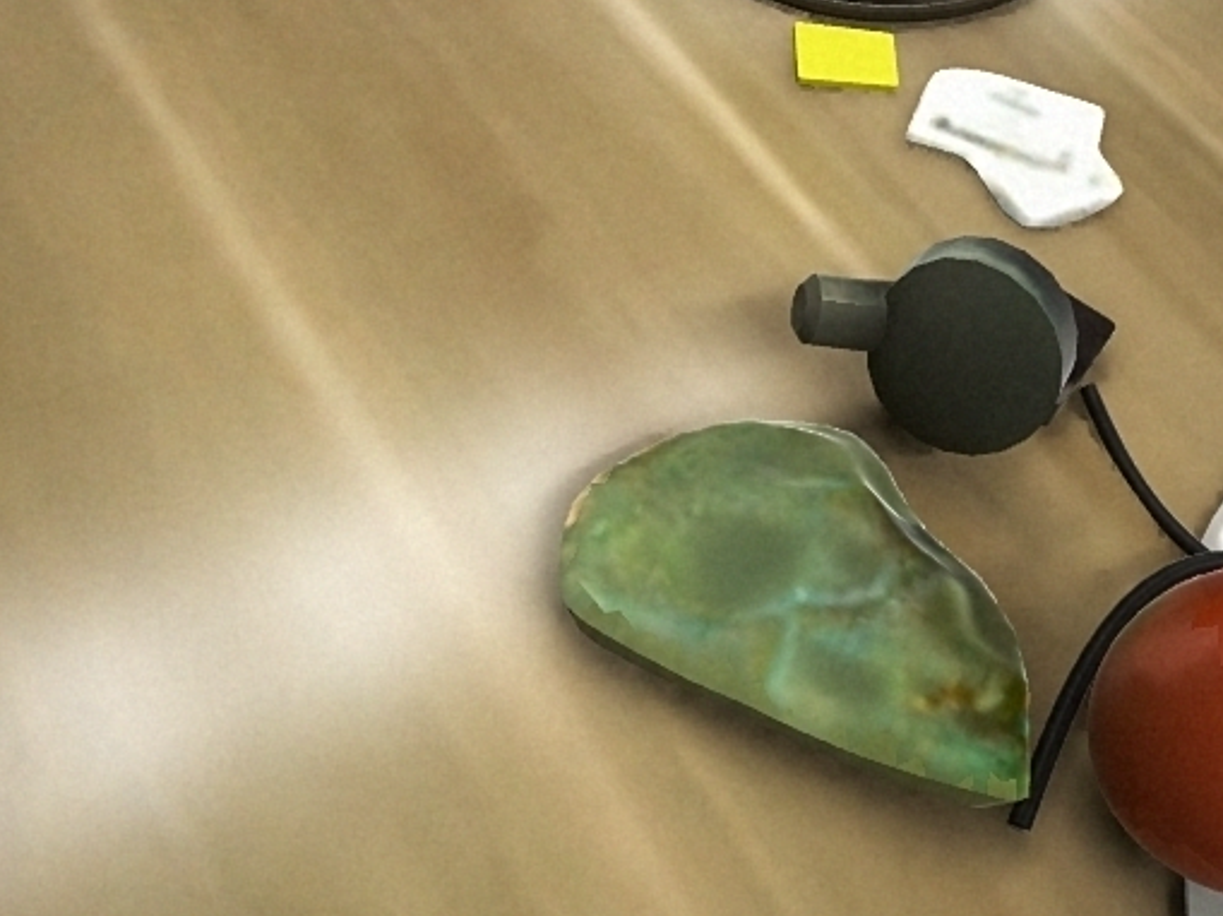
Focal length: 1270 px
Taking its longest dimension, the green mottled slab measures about 0.113 m.
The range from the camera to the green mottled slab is 0.301 m.
